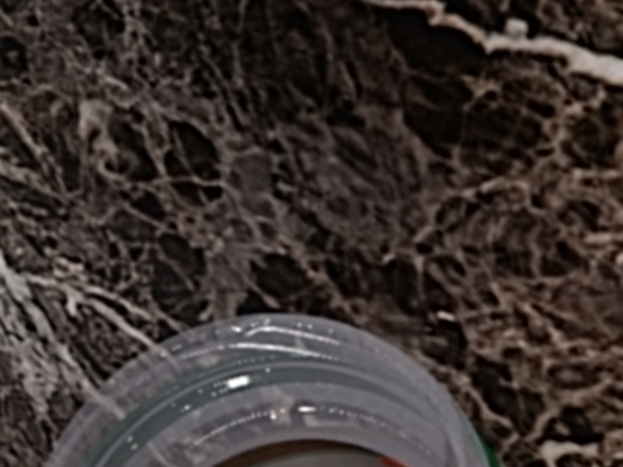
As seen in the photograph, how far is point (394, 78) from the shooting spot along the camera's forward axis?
0.241 meters

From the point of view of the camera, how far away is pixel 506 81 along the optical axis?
23.0cm

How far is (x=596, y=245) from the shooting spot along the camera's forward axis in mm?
228

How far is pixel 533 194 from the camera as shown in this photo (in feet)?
0.761

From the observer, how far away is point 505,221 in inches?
9.28

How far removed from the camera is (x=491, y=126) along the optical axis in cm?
23.3

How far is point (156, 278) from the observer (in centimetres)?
27.6

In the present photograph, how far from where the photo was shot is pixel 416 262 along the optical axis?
246 mm

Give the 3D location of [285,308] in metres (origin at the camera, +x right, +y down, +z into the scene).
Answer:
(-0.006, 0.017, 0.262)

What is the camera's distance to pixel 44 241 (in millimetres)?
289
